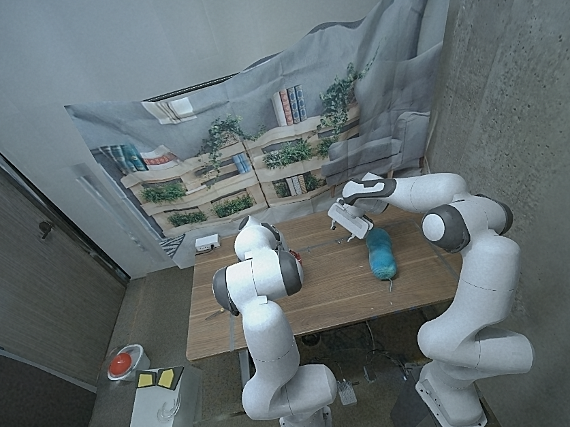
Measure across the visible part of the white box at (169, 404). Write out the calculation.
Physical span ≈ 39.0 cm
Opposite edges: (135, 401), (195, 408)
Span in the image = √((195 - 135)² + (408 - 401)²) = 60 px
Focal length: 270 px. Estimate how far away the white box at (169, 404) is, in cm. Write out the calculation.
Distance from the camera = focal length × physical span / span in the image = 270 × 39.0 / 60 = 175.5 cm
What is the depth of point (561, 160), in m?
0.871
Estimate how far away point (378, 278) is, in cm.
128.6
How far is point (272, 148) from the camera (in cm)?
134.4
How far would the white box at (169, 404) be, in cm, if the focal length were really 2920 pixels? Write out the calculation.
Distance from the camera = focal length × physical span / span in the image = 2920 × 39.0 / 60 = 1898.0 cm
